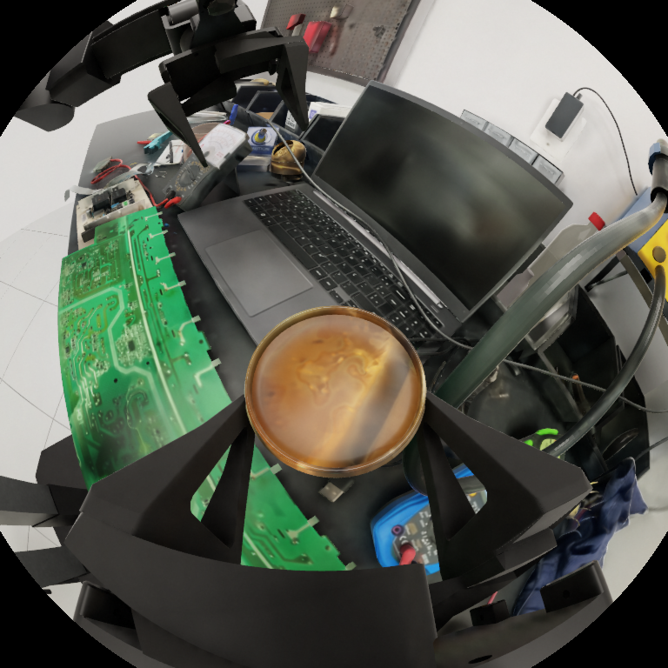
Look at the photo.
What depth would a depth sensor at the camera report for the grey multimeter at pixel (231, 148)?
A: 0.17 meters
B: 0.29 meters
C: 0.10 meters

B: 0.29 meters

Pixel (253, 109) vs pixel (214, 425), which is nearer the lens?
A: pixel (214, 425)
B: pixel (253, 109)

A: pixel (214, 425)

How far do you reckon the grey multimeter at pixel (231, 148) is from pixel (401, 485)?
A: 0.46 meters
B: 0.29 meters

A: 0.46 meters

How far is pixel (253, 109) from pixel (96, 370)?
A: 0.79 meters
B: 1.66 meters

A: 0.79 meters

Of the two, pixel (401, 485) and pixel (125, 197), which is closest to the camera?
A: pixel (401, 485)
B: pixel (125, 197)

A: pixel (401, 485)

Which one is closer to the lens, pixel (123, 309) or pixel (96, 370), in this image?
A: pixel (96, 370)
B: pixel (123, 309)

A: pixel (96, 370)

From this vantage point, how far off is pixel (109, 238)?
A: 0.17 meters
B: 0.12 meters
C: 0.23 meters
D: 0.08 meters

C: 0.23 meters

